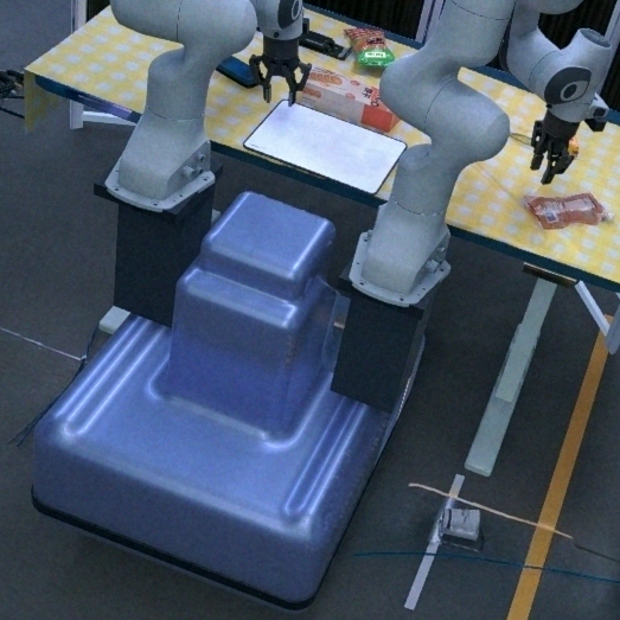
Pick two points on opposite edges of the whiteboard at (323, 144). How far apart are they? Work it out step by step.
True size ~ 30.3 cm
Endpoints: (262, 122), (392, 170)
Size in pixels = sqrt((392 - 262)**2 + (170 - 122)**2) = 139 px
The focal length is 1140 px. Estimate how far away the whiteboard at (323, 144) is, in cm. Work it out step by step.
Distance = focal length * true size / size in pixels = 1140 * 30.3 / 139 = 248.5 cm
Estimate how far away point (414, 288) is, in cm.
212.0
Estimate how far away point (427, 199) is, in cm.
205.7
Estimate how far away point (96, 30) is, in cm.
258.7
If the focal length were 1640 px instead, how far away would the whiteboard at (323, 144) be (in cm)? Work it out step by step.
Distance = focal length * true size / size in pixels = 1640 * 30.3 / 139 = 357.5 cm
